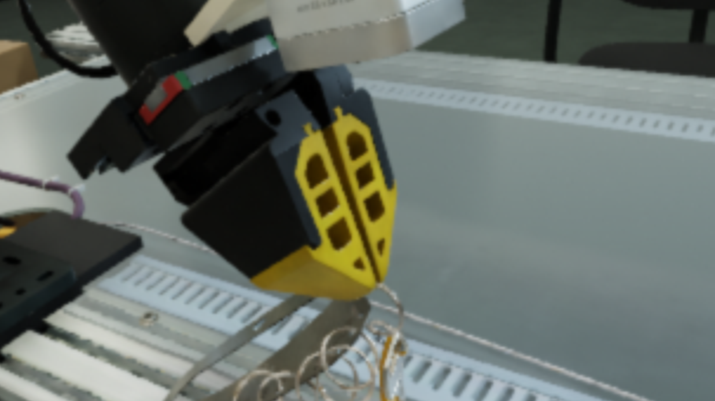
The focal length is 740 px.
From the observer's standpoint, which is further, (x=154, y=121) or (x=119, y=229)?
(x=119, y=229)

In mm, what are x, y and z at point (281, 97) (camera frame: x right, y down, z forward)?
(-24, -33, 236)

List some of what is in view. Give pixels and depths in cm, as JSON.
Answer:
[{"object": "keys", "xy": [392, 376], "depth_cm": 27.2}]

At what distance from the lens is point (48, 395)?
1.235 ft

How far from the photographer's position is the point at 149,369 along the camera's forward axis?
393 mm

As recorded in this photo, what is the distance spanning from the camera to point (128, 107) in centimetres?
22.1

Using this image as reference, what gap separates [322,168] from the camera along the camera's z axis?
24.3cm

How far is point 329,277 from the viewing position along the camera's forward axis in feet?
0.812

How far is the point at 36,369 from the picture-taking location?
1.301 feet

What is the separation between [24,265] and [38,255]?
0.45 inches

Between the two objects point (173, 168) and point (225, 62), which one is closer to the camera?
point (225, 62)

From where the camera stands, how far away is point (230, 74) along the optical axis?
218 millimetres

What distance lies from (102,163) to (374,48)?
0.359 ft

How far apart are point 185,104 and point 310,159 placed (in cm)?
5.1

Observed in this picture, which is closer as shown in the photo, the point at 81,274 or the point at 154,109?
the point at 154,109

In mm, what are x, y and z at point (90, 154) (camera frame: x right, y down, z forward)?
(-86, -15, 236)

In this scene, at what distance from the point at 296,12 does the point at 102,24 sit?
8.3cm

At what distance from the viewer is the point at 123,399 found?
1.213ft
